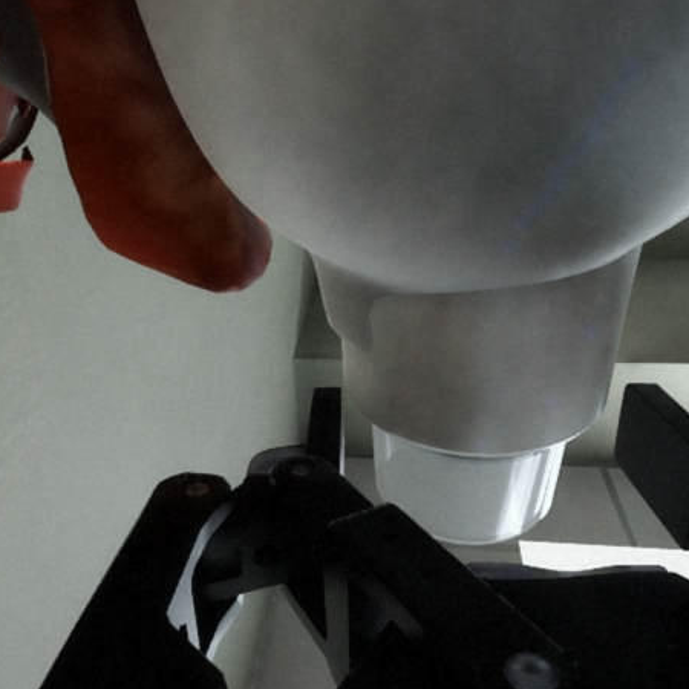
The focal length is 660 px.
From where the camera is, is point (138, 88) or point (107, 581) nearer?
point (107, 581)

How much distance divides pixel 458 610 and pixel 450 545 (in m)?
1.839

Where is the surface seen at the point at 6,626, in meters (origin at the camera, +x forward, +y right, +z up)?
(0.544, -0.296, -0.248)

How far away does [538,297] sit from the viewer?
0.366 ft

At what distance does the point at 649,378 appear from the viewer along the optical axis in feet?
6.381

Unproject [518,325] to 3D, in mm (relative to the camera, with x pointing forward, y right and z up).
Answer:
(114, 29, 3)

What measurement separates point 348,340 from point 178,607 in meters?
0.063

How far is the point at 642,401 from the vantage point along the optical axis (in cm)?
15.2

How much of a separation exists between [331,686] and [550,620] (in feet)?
5.117

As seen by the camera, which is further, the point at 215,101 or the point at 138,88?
the point at 138,88

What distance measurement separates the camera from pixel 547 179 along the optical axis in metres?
0.083

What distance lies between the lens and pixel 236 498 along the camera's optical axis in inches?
4.76

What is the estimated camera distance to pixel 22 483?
56.9 centimetres

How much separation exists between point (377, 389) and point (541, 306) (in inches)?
1.43

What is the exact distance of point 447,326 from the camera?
0.116 m

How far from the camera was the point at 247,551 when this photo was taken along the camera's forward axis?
4.53 inches

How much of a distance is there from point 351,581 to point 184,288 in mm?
955

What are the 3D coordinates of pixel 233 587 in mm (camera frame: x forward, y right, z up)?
(116, -20, -44)

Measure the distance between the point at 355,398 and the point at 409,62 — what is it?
0.275 ft

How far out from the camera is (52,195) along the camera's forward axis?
0.625m
